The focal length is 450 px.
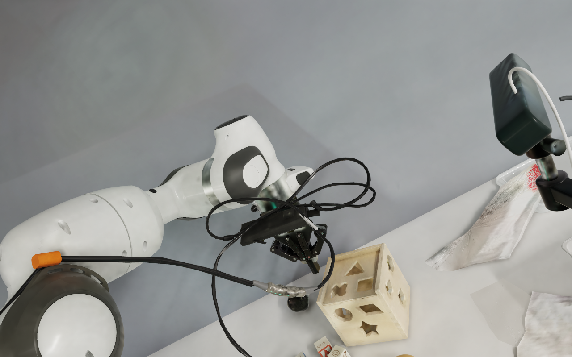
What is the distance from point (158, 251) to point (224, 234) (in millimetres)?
184

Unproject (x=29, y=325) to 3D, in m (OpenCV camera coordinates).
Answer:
(-0.208, 0.119, 0.363)

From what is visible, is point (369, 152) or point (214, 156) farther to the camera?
point (369, 152)

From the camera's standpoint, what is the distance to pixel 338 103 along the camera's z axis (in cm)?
108.6

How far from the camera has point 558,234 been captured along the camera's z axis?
92.7 centimetres

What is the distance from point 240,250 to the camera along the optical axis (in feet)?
4.025

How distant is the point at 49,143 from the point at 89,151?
3.69 inches

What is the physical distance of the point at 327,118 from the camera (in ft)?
3.605

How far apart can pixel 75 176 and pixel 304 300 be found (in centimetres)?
65.2

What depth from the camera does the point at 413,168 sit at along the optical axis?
116.5cm

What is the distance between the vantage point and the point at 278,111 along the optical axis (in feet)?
3.556

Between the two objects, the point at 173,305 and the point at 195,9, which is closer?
the point at 195,9

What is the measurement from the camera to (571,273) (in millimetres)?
835

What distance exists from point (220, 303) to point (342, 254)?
1.518ft

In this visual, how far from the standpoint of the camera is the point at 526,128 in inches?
14.11

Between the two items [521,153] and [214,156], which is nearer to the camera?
[521,153]

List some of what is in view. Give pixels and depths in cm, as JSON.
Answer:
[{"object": "wooden shape sorter box", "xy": [372, 314], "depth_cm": 89.5}, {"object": "crumpled whitish bag", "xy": [511, 198], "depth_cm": 104.9}]

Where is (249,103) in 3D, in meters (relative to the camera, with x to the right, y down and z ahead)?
(-0.088, -0.180, 1.072)
